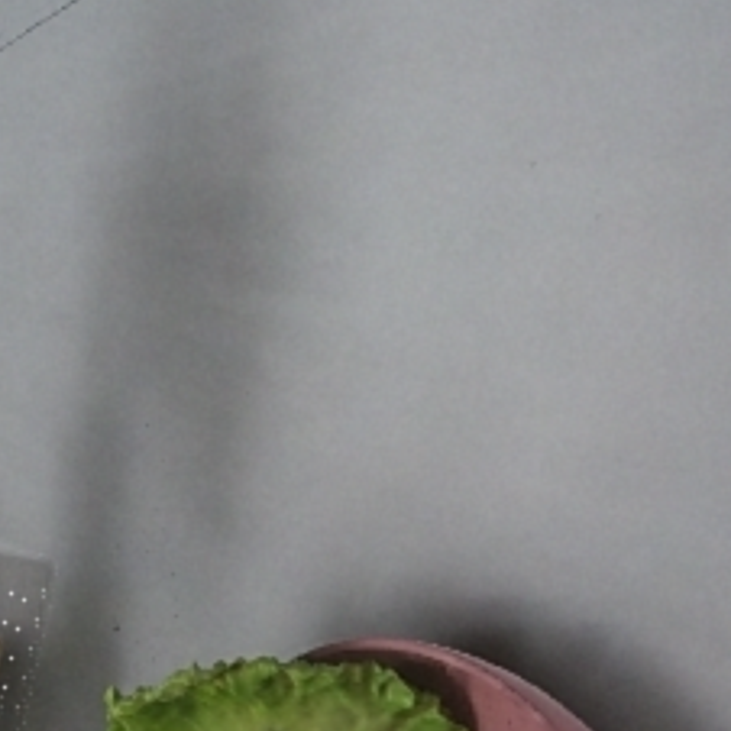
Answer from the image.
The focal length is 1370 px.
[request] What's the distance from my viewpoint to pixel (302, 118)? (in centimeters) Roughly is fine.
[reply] 49 centimeters
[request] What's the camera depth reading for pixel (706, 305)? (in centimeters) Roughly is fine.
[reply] 35 centimeters
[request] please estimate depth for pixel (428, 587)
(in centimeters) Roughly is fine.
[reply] 40 centimeters
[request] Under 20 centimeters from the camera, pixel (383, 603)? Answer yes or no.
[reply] no
